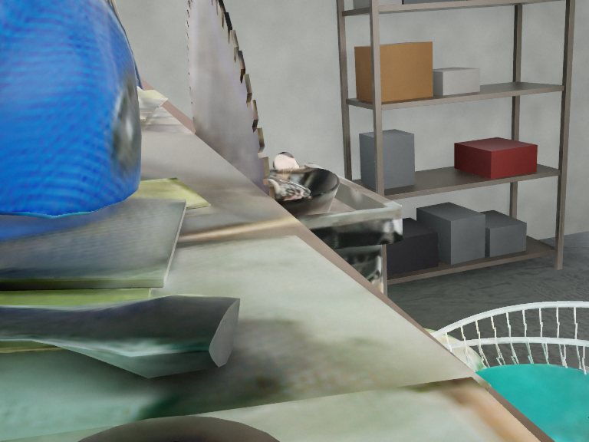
the white fan guard near (557, 341) camera depth	64 centimeters
3D distance between the spot at (235, 75) and the white fan guard near (557, 341)	54 centimeters
the white wire fan cage near (451, 326) or the dark handle near (156, 322) in front	The dark handle
the spot at (66, 71) depth (from camera)	13 centimeters
the spot at (63, 42) camera depth	13 centimeters
the circular saw blade near (225, 110) depth value	25 centimeters
which farther the spot at (17, 240) vs the spot at (235, 75)	The spot at (235, 75)
the spot at (170, 344) depth	8 centimeters
